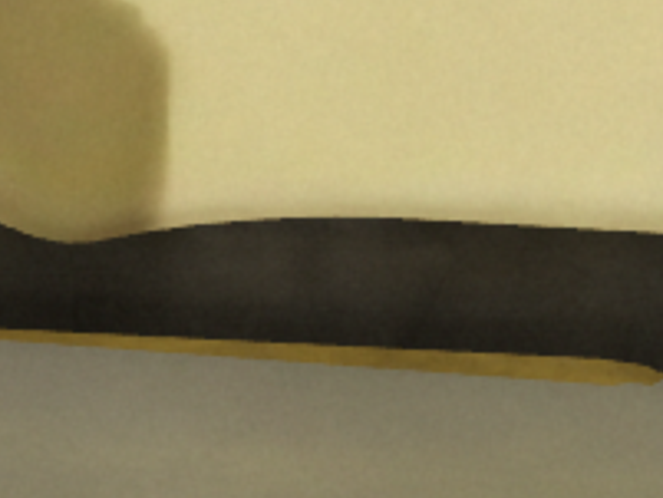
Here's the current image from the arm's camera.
Operator: Give me the depth of the surface at column 598, row 67.
Robot: From the lens, the surface at column 598, row 67 is about 0.154 m away.
Operator: I want to know how far the surface at column 549, row 361 is from the camera.
Robot: The distance from the camera to the surface at column 549, row 361 is 0.194 m.
Operator: Does the surface at column 21, row 67 or the surface at column 628, row 407 sit farther from the camera?
Robot: As for the surface at column 21, row 67 and the surface at column 628, row 407, the farther away is the surface at column 628, row 407.
Operator: need distance the surface at column 628, row 407 to the surface at column 549, row 361
Robot: The Euclidean distance from the surface at column 628, row 407 to the surface at column 549, row 361 measures 0.010 m.
Operator: The surface at column 298, row 37 to the surface at column 598, row 67, how far?
Robot: Between the surface at column 298, row 37 and the surface at column 598, row 67, the distance is 0.025 m.
Operator: If you measured straight from the surface at column 446, row 331 to the surface at column 21, row 67 with a ruler, what would you get?
Robot: The estimated distance from the surface at column 21, row 67 to the surface at column 446, row 331 is 0.066 m.
Operator: checking depth order, the surface at column 338, row 120 or the surface at column 446, row 331 nearer the camera?
Robot: Out of the surface at column 338, row 120 and the surface at column 446, row 331, closest to the camera is the surface at column 338, row 120.
